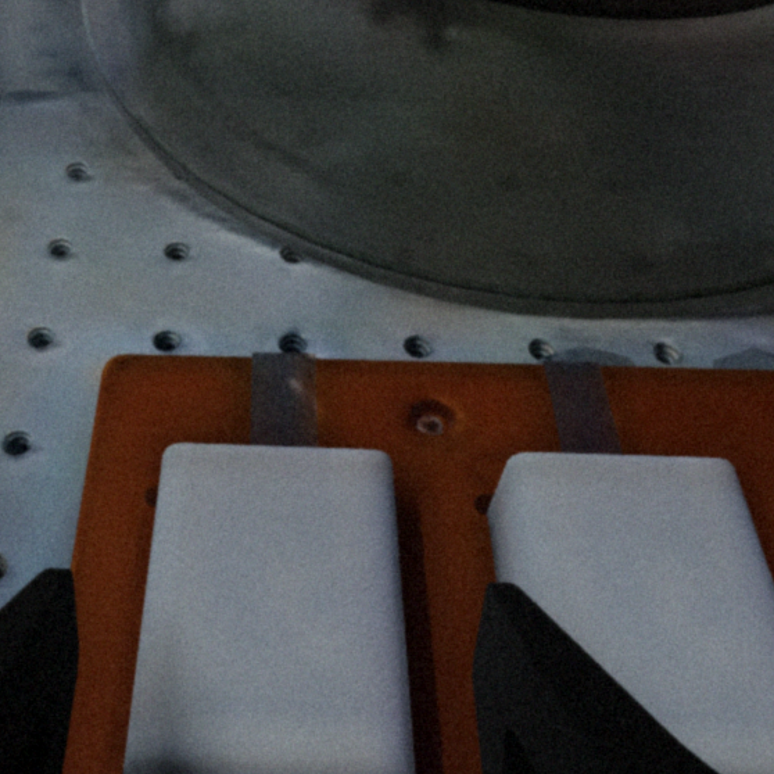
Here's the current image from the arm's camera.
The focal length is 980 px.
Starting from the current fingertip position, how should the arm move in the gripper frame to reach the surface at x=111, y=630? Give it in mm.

left 23 millimeters, then down 21 millimeters, then forward 18 millimeters

